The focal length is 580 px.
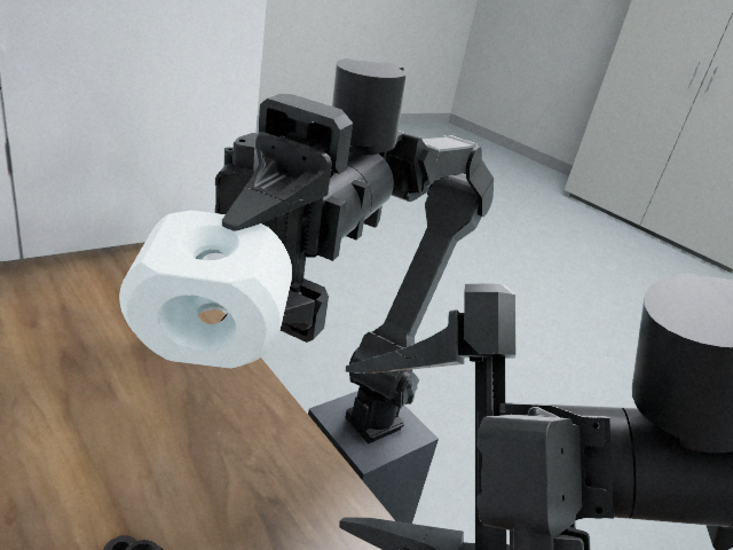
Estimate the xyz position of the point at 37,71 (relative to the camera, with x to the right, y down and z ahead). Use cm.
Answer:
(-45.9, -28.3, 80.3)

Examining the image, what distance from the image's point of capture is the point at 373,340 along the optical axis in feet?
2.503

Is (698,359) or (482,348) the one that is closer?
(698,359)

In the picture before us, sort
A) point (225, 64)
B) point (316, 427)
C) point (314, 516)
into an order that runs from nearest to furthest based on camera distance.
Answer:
point (314, 516) → point (316, 427) → point (225, 64)

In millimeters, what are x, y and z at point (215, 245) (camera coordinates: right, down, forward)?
(-92, -18, 352)

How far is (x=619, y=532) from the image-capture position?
158.4cm

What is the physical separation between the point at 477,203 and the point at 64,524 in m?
0.579

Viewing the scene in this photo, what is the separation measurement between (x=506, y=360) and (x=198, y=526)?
179.9 centimetres

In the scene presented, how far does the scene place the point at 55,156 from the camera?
2.855 feet

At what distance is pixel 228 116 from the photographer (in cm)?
101.0

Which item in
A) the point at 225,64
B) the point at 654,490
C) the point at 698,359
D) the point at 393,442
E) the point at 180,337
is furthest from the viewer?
the point at 225,64

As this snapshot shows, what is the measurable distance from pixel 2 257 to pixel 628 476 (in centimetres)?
93.3

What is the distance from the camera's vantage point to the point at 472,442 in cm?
178.9

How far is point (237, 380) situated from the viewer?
2.438ft

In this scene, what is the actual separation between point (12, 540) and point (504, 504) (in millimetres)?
479

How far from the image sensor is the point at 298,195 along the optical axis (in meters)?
0.369

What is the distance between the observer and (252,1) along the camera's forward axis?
939mm

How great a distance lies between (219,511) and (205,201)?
0.633m

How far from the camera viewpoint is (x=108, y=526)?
539 mm

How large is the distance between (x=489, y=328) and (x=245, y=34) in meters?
0.822

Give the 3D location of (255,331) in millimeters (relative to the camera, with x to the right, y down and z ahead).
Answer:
(-65, 33, 337)

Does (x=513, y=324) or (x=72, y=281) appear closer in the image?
(x=513, y=324)

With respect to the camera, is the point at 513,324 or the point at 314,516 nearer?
the point at 513,324
